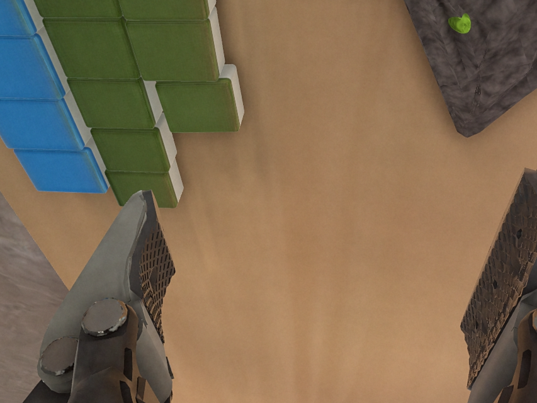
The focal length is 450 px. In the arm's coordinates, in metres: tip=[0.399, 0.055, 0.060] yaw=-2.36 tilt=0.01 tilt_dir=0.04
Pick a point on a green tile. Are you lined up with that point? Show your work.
Green tile: pixel (106, 48)
Spot straight below the gripper: (334, 32)
Offset right in the picture ~ -0.100 m
Offset up in the picture ~ 0.001 m
Picture right, in the arm's axes = (cos(yaw), sin(yaw)) = (cos(-2.36), sin(-2.36)) = (-0.710, -0.704)
Picture up, in the arm's axes = (-sin(yaw), cos(yaw)) = (0.704, -0.710)
Move = offset right * picture right + offset up * picture up = -0.100 * (-0.710, -0.704) + 0.001 * (0.704, -0.710) = (0.072, 0.070) m
New position = tip + move = (0.399, 0.055) + (0.072, 0.070) = (0.471, 0.125) m
Distance to move = sqrt(0.072**2 + 0.070**2) = 0.100 m
Lined up (within 0.02 m)? 0.100 >= 0.02, so no
